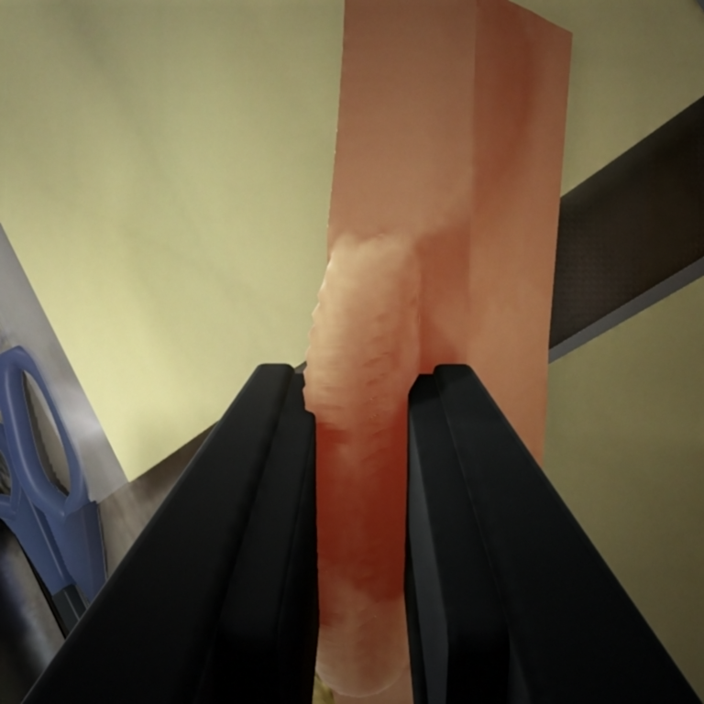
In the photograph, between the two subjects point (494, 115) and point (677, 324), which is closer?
point (494, 115)

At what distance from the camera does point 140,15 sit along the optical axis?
7.24 inches

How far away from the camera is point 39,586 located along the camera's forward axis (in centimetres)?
30.7

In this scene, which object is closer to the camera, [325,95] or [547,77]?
[547,77]

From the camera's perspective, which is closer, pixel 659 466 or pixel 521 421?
pixel 521 421

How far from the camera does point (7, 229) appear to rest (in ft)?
0.812

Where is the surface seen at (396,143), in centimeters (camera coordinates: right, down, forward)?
(0.5, -2.1, 7.1)

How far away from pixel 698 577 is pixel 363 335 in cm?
10.7

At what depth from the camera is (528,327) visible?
0.100 meters

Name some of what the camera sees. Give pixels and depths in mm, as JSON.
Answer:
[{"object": "blue handled scissors", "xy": [56, 537], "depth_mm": 269}]

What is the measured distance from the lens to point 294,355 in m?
0.180

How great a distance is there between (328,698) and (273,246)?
0.125 metres

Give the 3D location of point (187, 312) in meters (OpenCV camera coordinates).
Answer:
(-0.048, -0.012, 0.201)

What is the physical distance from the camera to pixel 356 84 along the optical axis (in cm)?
7.1

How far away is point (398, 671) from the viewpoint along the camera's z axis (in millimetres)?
77

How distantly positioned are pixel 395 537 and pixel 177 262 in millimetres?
149

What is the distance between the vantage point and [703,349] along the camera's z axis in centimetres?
12.2

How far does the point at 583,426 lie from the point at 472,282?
0.075 m
